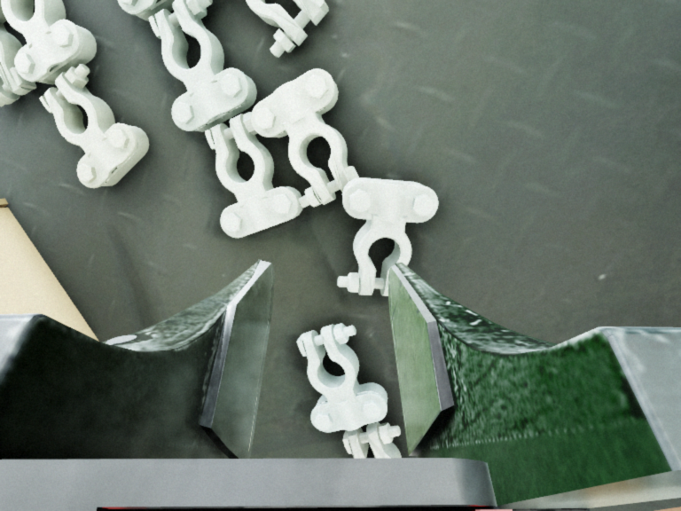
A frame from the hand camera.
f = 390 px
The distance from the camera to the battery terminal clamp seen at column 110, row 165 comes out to 23 centimeters.
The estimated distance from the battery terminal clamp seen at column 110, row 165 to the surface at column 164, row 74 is 6 centimeters.
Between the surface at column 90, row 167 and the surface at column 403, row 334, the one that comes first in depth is the surface at column 403, row 334.
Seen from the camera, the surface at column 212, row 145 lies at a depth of 21 centimeters.
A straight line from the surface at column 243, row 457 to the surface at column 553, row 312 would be 17 centimeters long.
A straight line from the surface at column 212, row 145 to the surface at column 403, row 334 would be 15 centimeters long.
